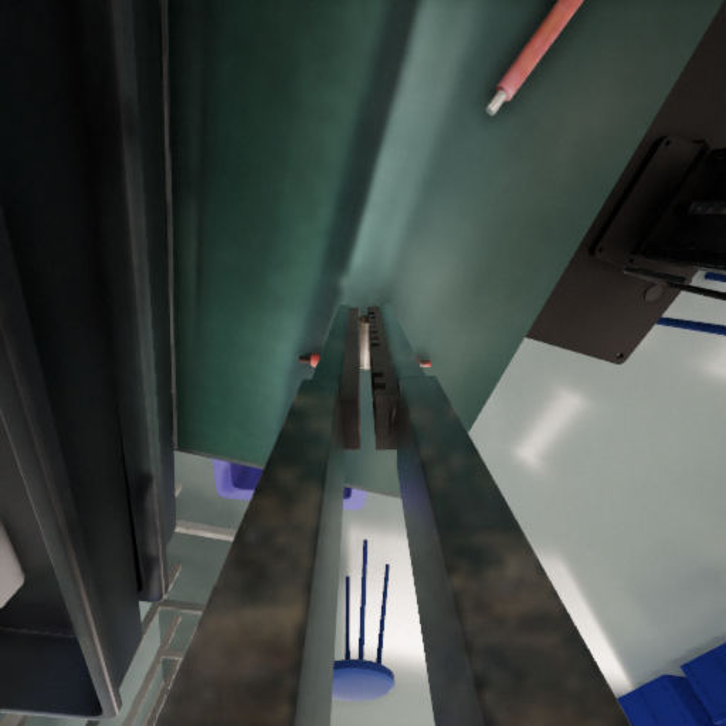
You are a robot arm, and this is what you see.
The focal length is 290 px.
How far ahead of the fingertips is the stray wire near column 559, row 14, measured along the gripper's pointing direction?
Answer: 0.9 centimetres
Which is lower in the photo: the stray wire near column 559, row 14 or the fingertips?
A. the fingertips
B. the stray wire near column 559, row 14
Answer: A
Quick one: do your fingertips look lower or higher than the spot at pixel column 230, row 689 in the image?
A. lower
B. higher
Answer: B
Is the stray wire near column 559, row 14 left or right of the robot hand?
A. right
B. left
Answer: A
